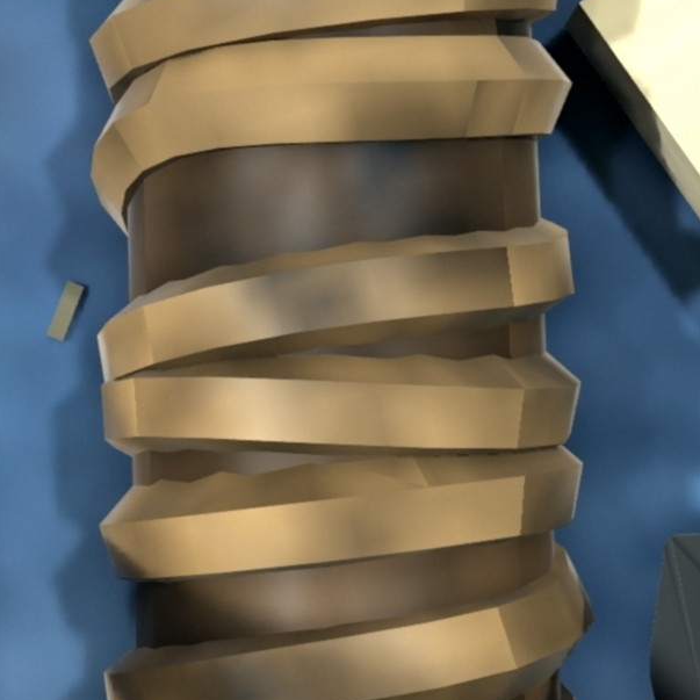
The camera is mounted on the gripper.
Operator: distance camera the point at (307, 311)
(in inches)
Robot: ~4 inches
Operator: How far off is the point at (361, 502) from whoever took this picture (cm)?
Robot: ~11 centimeters
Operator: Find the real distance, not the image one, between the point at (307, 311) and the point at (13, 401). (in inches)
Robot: ~2 inches
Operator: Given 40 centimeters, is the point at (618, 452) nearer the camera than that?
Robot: yes
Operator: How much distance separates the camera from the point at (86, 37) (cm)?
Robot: ~15 centimeters
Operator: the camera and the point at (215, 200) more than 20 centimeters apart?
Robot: no
